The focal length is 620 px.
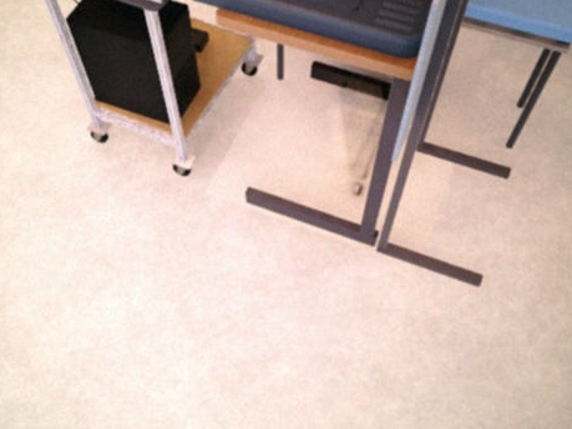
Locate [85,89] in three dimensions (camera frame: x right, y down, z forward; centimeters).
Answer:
(-54.7, -34.2, 168.1)

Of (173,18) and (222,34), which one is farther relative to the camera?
(222,34)

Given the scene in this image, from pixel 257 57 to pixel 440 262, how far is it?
85.9 cm

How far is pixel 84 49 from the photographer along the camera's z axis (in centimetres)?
157.5

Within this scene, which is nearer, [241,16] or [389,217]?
[241,16]

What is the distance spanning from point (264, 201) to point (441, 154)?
1.810 feet

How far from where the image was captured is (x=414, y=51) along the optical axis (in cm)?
112.5

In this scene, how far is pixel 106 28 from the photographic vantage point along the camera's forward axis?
1.49 metres

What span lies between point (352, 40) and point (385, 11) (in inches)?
3.07

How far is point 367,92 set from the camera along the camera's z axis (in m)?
2.00

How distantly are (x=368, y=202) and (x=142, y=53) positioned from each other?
0.66m

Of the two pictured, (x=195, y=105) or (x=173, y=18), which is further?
(x=195, y=105)

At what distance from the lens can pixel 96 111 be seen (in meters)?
1.75

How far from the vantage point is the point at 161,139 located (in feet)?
5.62

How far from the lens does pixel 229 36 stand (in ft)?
6.22

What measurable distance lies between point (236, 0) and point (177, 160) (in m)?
0.69

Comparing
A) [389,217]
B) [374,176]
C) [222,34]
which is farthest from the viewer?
[222,34]

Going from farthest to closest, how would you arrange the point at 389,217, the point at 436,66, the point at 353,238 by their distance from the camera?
the point at 353,238, the point at 389,217, the point at 436,66

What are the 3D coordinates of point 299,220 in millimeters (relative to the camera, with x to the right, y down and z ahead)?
(38, 15, 1754)

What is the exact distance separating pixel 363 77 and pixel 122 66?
774 mm

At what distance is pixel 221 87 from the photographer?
180.5cm

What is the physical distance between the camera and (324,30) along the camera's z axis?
1.15m

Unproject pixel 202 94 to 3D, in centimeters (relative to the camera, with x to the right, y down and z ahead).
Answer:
(-23.9, -34.5, 177.5)
